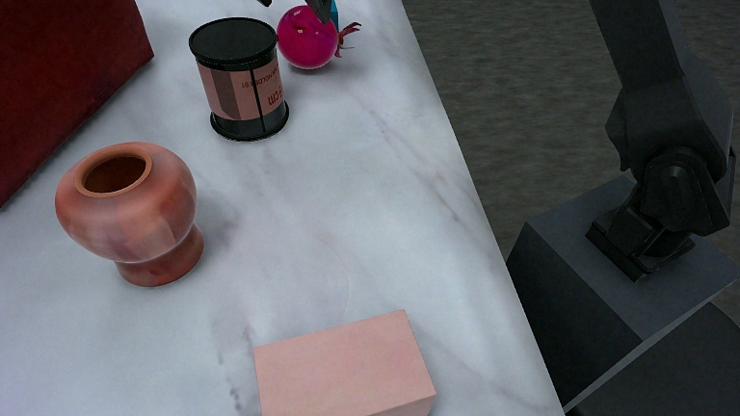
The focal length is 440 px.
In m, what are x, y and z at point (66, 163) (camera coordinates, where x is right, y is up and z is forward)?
(-0.321, 0.047, 0.462)

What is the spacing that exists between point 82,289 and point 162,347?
95mm

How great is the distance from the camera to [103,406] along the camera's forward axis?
1.009 ft

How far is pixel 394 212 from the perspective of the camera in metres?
0.431

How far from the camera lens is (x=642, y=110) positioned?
11.96 inches

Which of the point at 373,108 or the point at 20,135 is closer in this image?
the point at 20,135

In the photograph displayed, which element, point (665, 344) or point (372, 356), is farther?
point (665, 344)

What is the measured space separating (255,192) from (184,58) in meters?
0.281

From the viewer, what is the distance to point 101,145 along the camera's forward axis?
480mm

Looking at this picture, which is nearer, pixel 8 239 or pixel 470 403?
pixel 470 403

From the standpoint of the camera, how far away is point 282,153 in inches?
18.92

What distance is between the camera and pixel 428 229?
1.370ft

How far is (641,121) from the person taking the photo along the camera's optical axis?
1.002 feet

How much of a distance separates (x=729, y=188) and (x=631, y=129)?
0.094 meters

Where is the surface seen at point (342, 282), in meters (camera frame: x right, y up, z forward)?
(-0.024, -0.065, 0.378)

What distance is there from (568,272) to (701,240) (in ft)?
0.464

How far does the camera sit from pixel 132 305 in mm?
358
